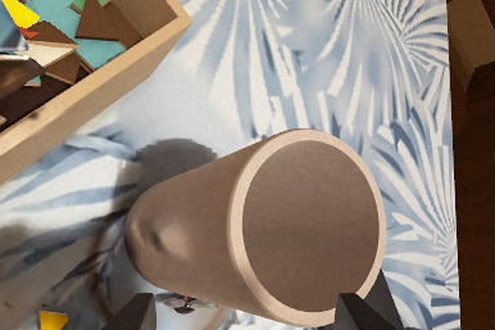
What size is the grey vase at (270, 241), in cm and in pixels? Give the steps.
True size ~ 14.0 cm
Edges: (160, 288), (380, 196)
Size in pixels = sqrt((380 - 160)**2 + (288 - 196)**2) = 238 px
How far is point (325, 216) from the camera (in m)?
0.211
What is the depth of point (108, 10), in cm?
23.2
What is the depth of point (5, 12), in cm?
19.7
